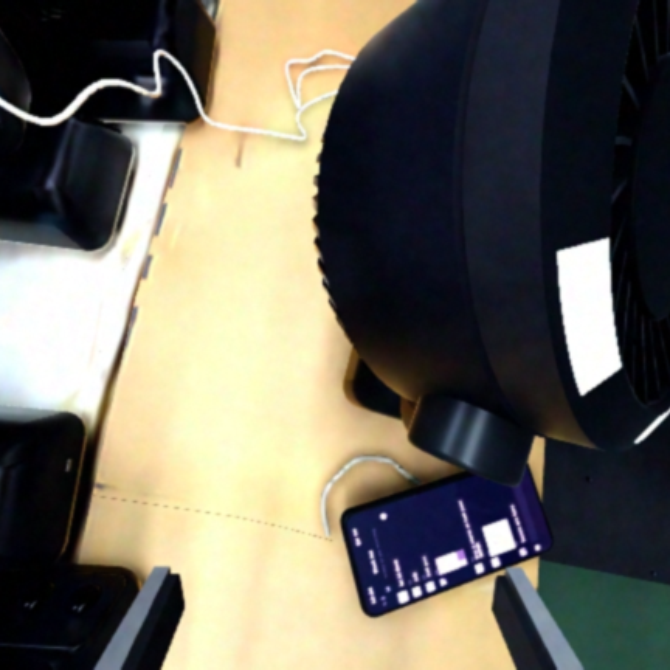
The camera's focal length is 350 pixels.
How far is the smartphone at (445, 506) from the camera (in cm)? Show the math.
Actual span ≈ 16.2 cm
Opposite edges: (346, 545), (531, 474)
Apparent span = √((531 − 346)² + (545 − 474)²) = 198 px
Distance = focal length × actual span / apparent span = 350 × 16.2 / 198 = 28.6 cm
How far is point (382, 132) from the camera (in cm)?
9.9
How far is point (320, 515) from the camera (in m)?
0.30
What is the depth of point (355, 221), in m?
0.11
